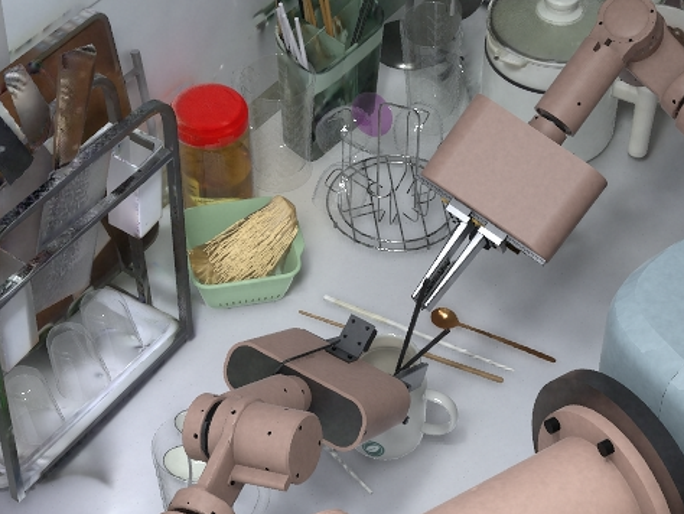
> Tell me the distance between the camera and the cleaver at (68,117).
Approx. 1.67 meters
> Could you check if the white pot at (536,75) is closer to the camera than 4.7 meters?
Yep
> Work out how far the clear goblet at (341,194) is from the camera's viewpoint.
Approx. 2.10 meters
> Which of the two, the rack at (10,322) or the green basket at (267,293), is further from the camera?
The green basket
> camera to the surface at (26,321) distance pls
Approx. 1.76 meters
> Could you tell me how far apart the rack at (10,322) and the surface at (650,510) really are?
Approx. 0.76 meters
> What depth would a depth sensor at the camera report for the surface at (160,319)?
Approx. 2.03 meters
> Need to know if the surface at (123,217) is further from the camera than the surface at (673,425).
Yep
